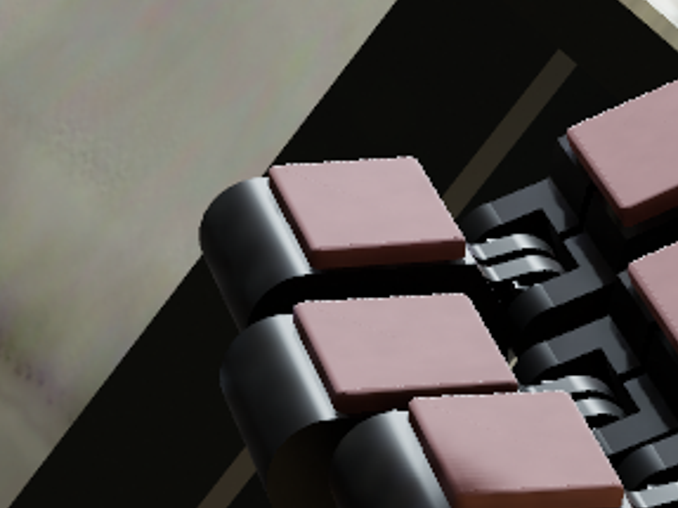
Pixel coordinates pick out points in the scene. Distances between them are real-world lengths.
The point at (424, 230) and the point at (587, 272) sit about 2.1 centimeters from each other.
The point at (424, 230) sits 48.3 centimeters from the camera.
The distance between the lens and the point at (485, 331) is 46.5 centimeters.
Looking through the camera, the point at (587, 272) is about 49.0 centimeters away.
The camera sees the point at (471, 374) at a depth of 45.5 centimeters.
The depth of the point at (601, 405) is 46.8 centimeters.
